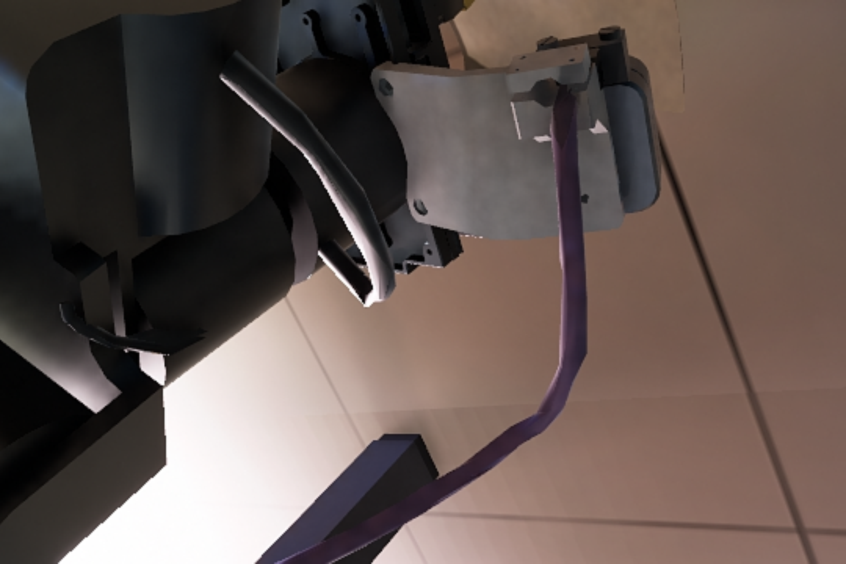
Question: Pixel (69,121): how far above or below the gripper axis, as the wrist camera sees it, in centimetres?
Answer: 1.0 cm up in the tool frame.

Question: From the wrist camera view, how far is pixel (97,295) from the fingertips, in centimetres?
Answer: 12.0 cm away.

Question: depth of pixel (69,121)
Use centimetres.
Answer: Approximately 17.1 cm.

